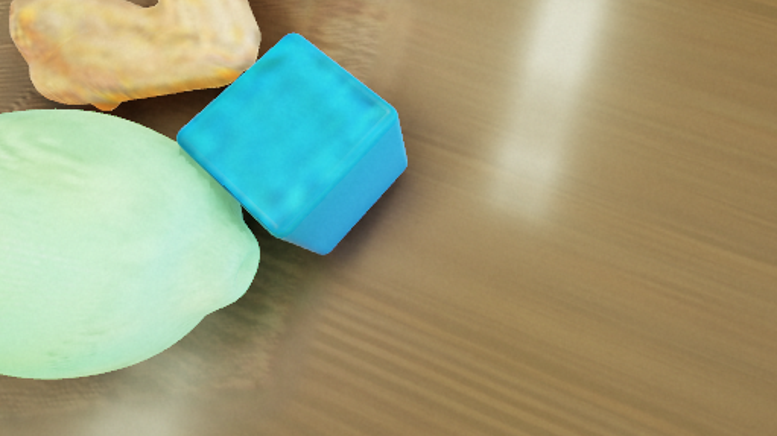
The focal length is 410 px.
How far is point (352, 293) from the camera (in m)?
0.091
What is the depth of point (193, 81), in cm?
9.9
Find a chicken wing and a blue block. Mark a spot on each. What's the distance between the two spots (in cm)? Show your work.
Chicken wing: pixel (82, 37), depth ≈ 9.5 cm
Blue block: pixel (338, 146), depth ≈ 7.0 cm
Gap in the image plane ≈ 7.0 cm
Depth gap = 9.5 - 7.0 = 2.5 cm
Straight-line distance = √(gap in the image plane² + depth gap²) = √(7.0² + 2.5²) = 7.4 cm
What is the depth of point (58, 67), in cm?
9.3
